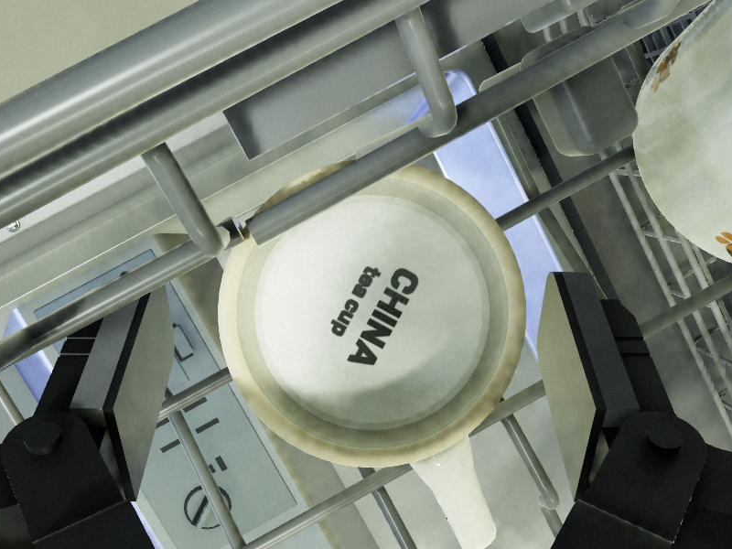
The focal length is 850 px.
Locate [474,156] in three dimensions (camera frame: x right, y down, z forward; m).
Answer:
(0.071, -0.077, 0.553)

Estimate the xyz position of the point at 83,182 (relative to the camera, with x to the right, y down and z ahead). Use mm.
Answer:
(-29, -10, 88)

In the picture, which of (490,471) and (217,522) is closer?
(217,522)

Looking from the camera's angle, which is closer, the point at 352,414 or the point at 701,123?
the point at 352,414

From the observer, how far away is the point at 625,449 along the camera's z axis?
0.12 m

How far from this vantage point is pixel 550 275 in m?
0.16

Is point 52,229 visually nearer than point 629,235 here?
Yes

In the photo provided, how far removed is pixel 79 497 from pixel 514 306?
74 mm

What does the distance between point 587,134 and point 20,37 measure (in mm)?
634

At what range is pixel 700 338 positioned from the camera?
57.9 cm

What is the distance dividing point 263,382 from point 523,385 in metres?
0.47

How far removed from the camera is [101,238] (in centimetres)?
51.7

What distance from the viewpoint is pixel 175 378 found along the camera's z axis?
0.54 metres

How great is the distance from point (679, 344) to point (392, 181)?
516mm

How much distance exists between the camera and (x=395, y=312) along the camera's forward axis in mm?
146

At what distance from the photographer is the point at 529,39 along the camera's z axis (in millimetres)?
567

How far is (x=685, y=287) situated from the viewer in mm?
527
